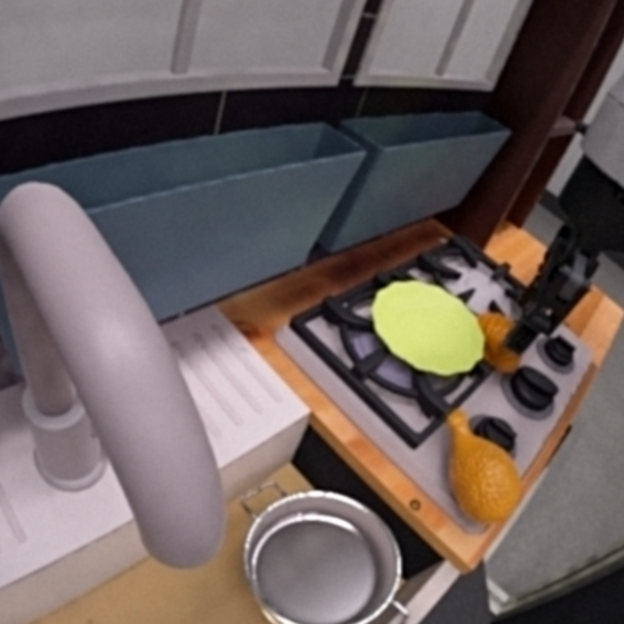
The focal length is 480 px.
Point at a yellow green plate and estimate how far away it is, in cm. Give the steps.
Pixel: (445, 344)
Opposite edges: (377, 296), (479, 359)
Size in the image = √((479 - 377)² + (359 - 296)²) = 120 px
Actual size ≈ 10.4 cm
Depth = focal length · actual size / size in the image = 480 · 10.4 / 120 = 41.6 cm
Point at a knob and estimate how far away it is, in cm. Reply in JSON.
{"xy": [534, 399], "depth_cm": 39.1}
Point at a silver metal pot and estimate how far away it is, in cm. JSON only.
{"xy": [308, 534], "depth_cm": 32.0}
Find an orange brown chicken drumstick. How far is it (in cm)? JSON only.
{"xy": [481, 465], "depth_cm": 29.0}
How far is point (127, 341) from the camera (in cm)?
9.2
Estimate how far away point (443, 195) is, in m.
0.519
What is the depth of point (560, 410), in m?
0.411
